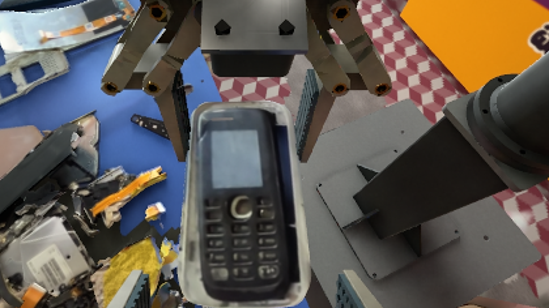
Any idea how far the narrow black strip located at (145, 122) is from the keypad phone located at (267, 244)? Straight line: 21.2 centimeters.
Report the depth value at the narrow black strip located at (145, 122). Around 30.7 centimeters.
Can you tell if the keypad phone located at (267, 244) is more than 40 centimeters away from the camera? no
